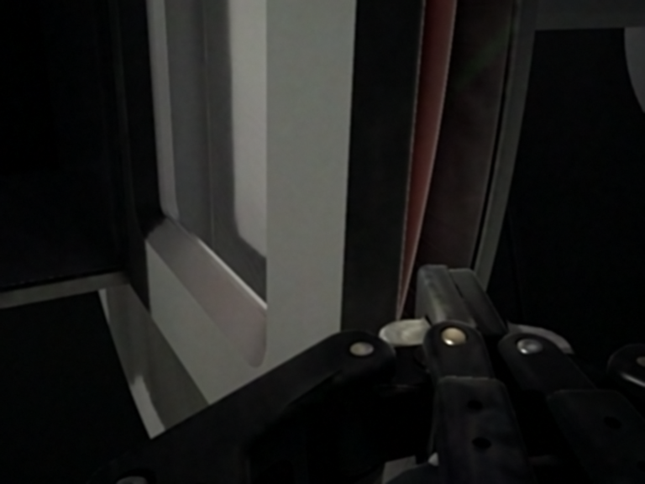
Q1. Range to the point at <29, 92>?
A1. Estimated at 55.4 cm.

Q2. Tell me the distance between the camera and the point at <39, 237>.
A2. Roughly 43.3 cm.

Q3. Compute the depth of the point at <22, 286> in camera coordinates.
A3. It's about 37.4 cm away.

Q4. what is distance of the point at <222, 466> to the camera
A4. Somewhere near 8.7 cm.

